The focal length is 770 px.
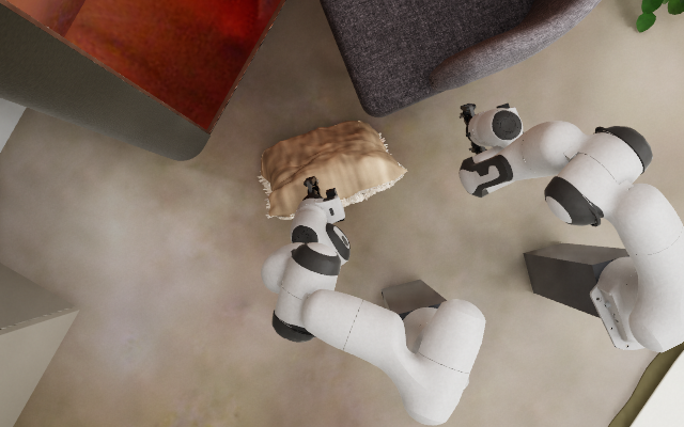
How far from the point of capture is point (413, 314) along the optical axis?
1.846 meters

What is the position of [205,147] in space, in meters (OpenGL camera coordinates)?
(-0.467, 0.225, -2.627)

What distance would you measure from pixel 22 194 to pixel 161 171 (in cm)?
48.5

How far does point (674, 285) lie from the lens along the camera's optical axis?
1433mm

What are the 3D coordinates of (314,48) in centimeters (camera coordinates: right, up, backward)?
(-9.3, 56.6, -262.7)

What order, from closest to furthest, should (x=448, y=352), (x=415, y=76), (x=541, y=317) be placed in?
1. (x=448, y=352)
2. (x=415, y=76)
3. (x=541, y=317)

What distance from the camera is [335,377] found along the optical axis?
2.612 m

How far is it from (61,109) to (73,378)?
143.7 centimetres

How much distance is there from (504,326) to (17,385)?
1585 millimetres

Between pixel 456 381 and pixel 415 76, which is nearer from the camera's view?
pixel 456 381

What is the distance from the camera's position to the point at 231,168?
2.625m

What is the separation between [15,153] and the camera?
2634 mm

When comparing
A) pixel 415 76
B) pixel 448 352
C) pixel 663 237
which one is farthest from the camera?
pixel 415 76

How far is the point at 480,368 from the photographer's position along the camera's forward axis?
8.552 ft

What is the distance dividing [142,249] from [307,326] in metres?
1.264

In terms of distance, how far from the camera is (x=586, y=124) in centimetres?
261.3

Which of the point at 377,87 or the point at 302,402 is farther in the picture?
the point at 302,402

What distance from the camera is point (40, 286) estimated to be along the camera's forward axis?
2574 mm

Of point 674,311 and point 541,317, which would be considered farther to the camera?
point 541,317

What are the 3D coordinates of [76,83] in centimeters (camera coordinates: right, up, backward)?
(-48.9, 23.9, -141.0)

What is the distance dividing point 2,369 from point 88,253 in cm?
56.5

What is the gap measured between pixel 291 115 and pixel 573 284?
1106mm

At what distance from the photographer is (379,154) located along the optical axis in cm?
226.6
